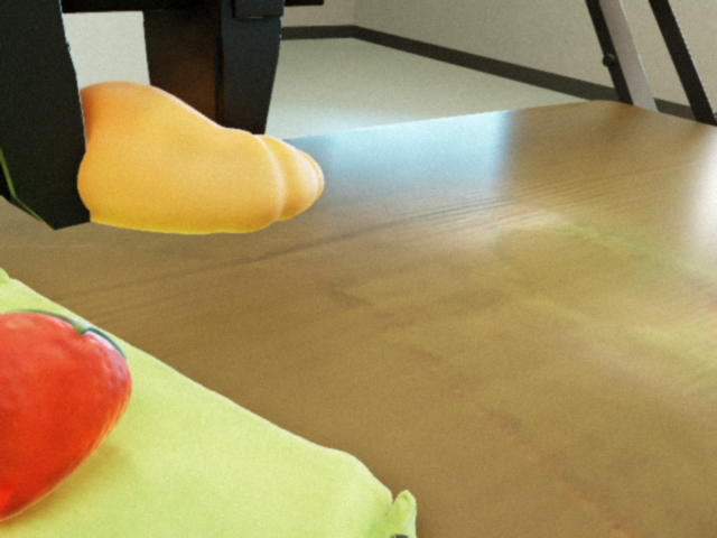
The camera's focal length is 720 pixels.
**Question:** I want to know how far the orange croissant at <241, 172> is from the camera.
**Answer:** about 129 mm

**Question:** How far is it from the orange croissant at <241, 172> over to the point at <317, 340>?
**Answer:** about 110 mm

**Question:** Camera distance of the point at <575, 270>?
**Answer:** about 292 mm

